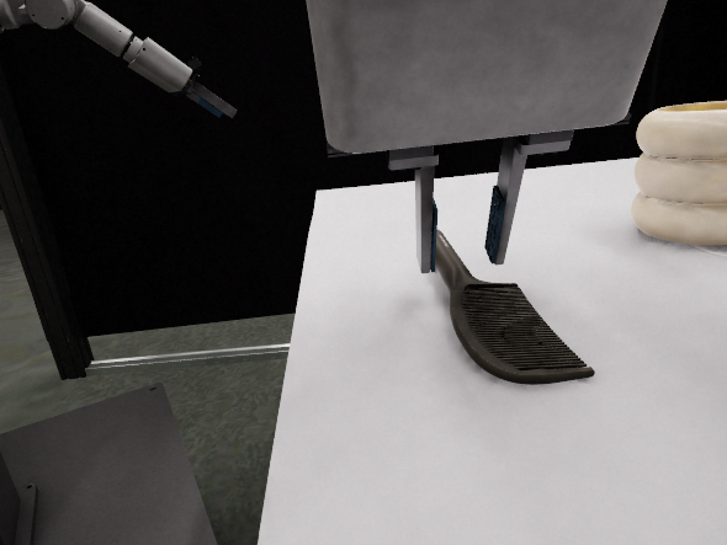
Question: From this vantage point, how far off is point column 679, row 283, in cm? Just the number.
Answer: 33.0

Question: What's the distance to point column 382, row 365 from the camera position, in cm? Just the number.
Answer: 26.7

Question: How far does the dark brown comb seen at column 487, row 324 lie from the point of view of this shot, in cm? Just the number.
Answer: 28.4

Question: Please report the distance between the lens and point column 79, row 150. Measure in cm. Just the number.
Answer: 145.1

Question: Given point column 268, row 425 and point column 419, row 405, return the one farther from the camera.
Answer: point column 268, row 425

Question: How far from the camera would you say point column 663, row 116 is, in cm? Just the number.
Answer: 38.3

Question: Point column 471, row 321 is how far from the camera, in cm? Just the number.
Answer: 28.6

